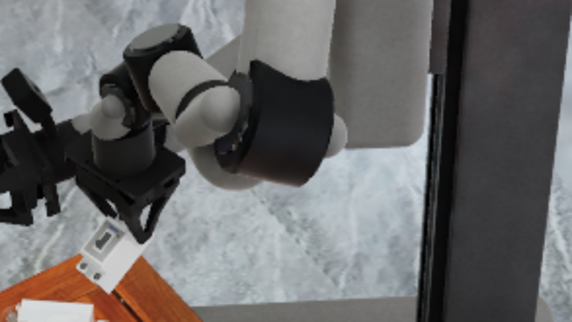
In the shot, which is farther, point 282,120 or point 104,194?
point 104,194

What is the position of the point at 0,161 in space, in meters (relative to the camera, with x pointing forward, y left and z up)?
(2.214, 0.286, 0.000)

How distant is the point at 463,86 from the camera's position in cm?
210.0

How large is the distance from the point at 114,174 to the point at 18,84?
0.157 meters

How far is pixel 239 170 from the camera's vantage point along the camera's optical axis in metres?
1.630

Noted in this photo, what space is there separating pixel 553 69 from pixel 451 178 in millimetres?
170

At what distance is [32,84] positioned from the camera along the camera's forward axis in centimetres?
213.0

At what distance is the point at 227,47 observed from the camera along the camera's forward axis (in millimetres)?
2231

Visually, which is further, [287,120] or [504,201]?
[504,201]

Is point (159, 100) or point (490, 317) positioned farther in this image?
point (490, 317)

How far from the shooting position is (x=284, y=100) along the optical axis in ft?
5.290

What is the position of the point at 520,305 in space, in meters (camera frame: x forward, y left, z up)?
(2.309, -0.245, -0.151)

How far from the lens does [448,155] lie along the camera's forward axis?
2.168 m

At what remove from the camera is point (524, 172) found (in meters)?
2.179

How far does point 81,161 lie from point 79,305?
18.6 cm

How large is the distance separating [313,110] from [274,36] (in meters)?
0.064

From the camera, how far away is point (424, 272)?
2375 mm
